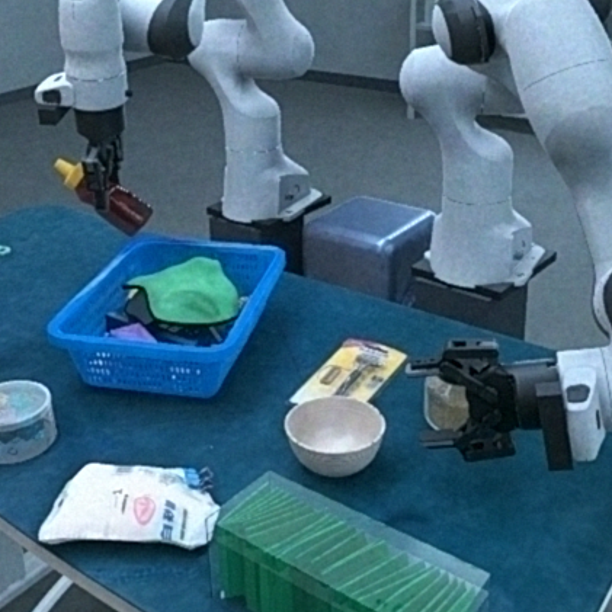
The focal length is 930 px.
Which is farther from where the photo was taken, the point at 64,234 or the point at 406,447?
the point at 64,234

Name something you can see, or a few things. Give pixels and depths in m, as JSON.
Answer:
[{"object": "blue basket", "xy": [86, 343], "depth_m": 1.221}, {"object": "clear box", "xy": [356, 547], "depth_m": 0.872}, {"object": "green cloth", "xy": [163, 298], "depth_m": 1.308}, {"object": "beige bowl", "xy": [340, 420], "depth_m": 1.177}, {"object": "white bag", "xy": [118, 496], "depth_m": 1.025}]

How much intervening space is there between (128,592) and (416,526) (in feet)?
1.031

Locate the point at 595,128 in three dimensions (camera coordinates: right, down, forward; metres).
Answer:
(0.312, -0.192, 1.004)

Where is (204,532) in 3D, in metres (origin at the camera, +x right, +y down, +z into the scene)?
(-0.111, 0.243, 1.025)

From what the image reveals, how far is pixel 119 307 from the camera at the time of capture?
1.382 m

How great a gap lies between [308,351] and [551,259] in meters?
0.521

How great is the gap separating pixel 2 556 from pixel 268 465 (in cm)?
101.1

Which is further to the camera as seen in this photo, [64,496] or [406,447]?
[406,447]

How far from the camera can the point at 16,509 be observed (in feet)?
3.529

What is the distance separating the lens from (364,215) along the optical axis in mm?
1796

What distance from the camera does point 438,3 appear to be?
112.0 centimetres

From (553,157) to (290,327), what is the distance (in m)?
0.541

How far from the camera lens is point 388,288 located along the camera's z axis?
1.721 metres

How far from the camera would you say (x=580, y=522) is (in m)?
1.050

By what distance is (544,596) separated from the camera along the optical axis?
0.954m

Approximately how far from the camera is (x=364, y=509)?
1.071 meters

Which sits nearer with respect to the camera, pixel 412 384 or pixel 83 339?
pixel 83 339
